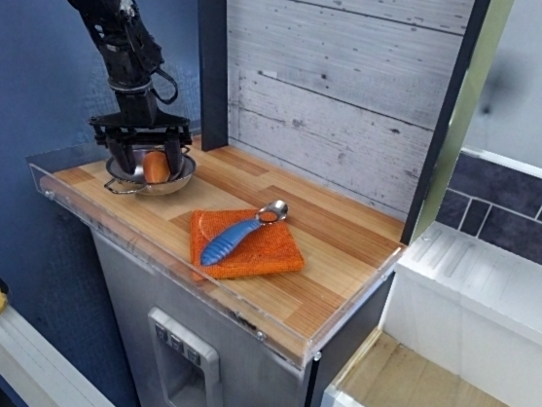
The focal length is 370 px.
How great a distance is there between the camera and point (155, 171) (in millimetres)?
468

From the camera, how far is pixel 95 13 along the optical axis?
35.1cm

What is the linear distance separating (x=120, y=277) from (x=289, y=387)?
27.7cm

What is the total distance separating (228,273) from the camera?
13.39 inches

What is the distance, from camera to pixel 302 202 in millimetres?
476

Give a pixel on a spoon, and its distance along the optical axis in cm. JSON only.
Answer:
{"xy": [206, 258], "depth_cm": 34.2}

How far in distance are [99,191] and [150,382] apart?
0.33m

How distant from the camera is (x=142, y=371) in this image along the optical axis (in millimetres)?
601

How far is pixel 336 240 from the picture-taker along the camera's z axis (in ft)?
1.33

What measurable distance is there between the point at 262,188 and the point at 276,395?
257 mm

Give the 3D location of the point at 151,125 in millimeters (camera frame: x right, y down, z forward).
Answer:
(-121, -78, 433)

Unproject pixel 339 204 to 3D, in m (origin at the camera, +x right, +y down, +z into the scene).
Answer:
(0.092, 0.005, 0.476)

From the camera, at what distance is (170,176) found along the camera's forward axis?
19.88 inches

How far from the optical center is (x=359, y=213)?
0.46m
